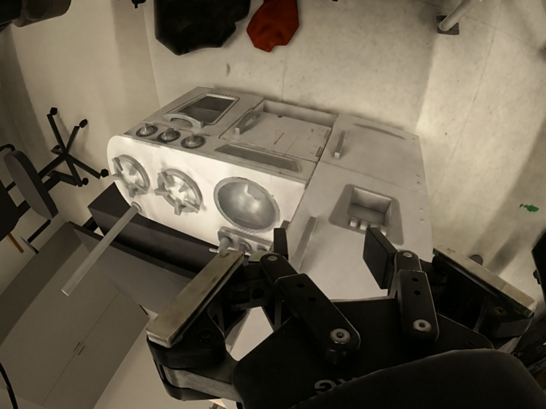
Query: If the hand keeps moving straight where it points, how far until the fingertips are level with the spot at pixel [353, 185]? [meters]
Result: 0.383 m
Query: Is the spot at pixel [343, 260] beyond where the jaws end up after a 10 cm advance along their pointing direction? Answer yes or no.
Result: yes
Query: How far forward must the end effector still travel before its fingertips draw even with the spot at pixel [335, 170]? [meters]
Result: 0.423 m
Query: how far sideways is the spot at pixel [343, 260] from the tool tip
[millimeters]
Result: right: 70 mm
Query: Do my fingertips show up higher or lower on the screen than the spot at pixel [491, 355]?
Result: higher
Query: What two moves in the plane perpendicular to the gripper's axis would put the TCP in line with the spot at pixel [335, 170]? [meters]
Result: right: 0.092 m / down: 0.032 m
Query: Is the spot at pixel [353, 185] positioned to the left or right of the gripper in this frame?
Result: right
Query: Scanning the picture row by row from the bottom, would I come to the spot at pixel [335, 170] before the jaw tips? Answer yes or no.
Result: no
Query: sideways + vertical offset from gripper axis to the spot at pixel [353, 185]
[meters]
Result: right: 0.123 m / down: 0.054 m
